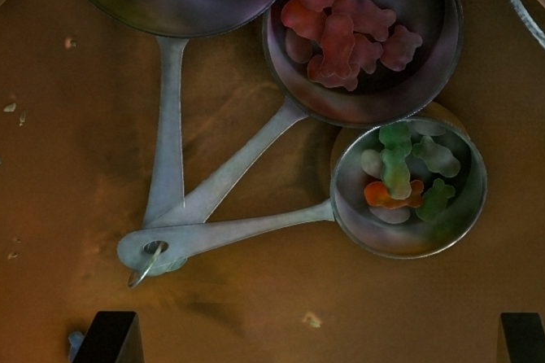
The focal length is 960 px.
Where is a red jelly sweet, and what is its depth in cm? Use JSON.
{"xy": [335, 45], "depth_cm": 36.4}
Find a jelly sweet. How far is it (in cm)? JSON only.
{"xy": [390, 170], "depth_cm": 39.1}
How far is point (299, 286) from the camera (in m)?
0.431
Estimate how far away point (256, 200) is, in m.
0.410
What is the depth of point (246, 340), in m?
0.442
